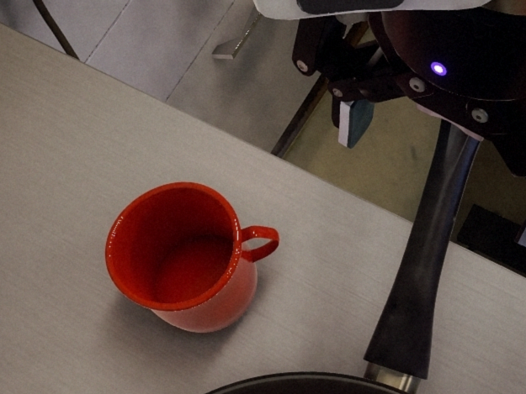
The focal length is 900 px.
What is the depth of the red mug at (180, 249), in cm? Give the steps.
True size ≈ 10.9 cm
Edges: (120, 213), (254, 294)
Apparent size = √((254 − 120)² + (294 − 213)²) = 157 px
Distance from the camera = focal length × true size ÷ apparent size = 900 × 10.9 ÷ 157 = 62.5 cm
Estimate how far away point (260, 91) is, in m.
1.463
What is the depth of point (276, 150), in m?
1.688
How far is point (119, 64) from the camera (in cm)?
109.1
